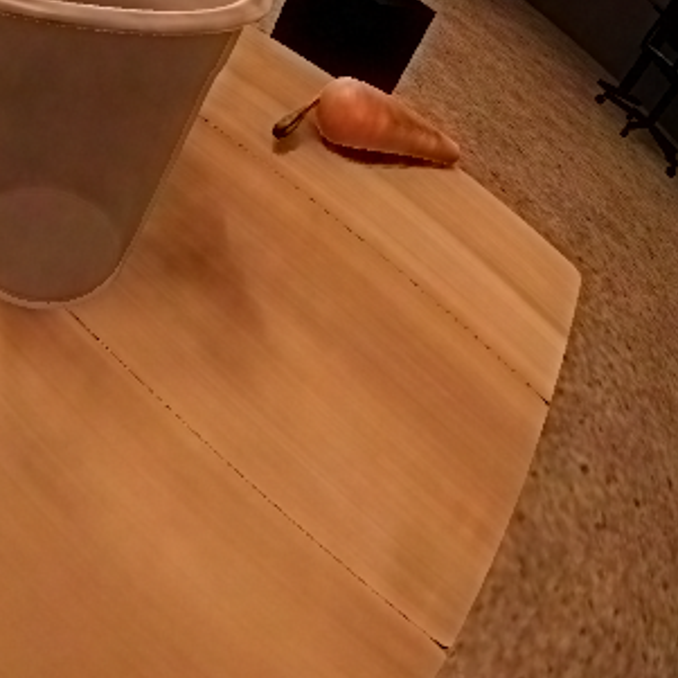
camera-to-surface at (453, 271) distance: 31.4 centimetres
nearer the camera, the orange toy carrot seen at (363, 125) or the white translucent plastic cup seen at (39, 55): The white translucent plastic cup
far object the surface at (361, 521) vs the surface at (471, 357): The surface at (471, 357)
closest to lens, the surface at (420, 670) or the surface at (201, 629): The surface at (201, 629)
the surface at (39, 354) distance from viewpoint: 17.3 centimetres
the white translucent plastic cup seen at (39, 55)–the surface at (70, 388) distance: 11.4 centimetres
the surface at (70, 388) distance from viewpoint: 17.2 centimetres
